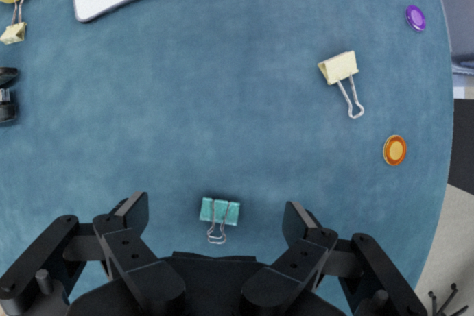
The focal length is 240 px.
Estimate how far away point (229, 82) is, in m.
0.18
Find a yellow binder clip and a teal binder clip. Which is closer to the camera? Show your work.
Yellow binder clip: at (344, 66), depth ≈ 16.8 cm
Teal binder clip: at (225, 212), depth ≈ 19.8 cm
Depths: 16.8 < 19.8
Answer: yellow binder clip
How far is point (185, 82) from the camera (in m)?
0.18
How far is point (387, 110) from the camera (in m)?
0.18
